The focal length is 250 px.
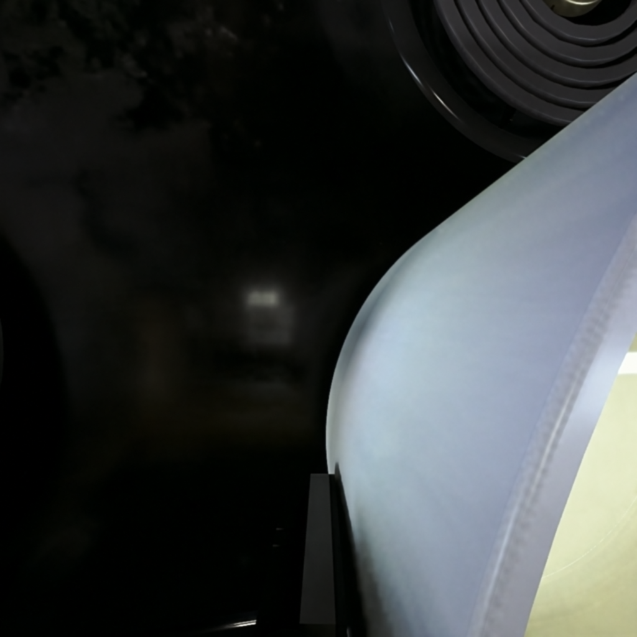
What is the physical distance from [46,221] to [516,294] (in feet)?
0.609

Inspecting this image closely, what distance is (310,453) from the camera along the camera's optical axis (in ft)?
0.465

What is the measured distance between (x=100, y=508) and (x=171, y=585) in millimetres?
58

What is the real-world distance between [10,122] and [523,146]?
26.9cm

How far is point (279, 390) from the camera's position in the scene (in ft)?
0.453

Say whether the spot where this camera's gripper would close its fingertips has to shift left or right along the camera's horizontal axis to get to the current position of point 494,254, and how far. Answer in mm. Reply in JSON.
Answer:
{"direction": "right", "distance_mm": 17}

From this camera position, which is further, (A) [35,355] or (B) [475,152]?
(B) [475,152]

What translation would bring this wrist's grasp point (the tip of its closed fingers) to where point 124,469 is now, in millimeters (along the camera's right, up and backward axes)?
(-109, -25, -66)

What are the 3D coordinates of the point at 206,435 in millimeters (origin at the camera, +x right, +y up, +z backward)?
(-61, -63, -134)

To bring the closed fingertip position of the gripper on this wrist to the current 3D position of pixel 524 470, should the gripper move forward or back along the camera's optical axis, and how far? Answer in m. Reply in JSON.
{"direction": "back", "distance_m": 0.045}

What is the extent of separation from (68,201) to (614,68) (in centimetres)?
30.5

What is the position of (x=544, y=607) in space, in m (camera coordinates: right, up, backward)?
(0.124, -0.158, -0.135)

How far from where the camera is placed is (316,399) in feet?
0.463

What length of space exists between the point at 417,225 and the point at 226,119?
0.118 metres

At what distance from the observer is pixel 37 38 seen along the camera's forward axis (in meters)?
0.117

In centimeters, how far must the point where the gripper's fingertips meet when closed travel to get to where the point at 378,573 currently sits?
3.6

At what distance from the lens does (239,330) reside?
5.28 inches

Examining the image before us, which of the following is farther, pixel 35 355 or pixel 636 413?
pixel 636 413

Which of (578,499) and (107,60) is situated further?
(578,499)

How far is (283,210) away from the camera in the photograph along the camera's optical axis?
0.442 feet

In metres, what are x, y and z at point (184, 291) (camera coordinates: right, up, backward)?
(-0.070, 0.014, -0.130)

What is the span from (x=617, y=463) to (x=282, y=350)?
21.1cm

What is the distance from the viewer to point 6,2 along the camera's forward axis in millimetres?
115

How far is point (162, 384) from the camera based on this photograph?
130 millimetres

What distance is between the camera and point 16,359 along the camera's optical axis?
12.1 cm
